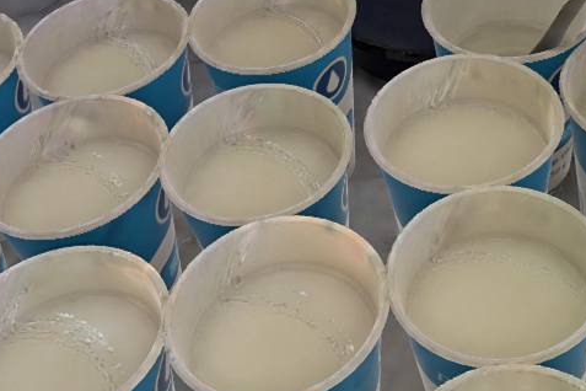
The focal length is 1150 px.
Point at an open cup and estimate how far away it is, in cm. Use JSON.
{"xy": [494, 97], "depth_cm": 44.3}
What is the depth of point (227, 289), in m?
0.39
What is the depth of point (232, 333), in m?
0.38
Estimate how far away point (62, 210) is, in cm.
43.5
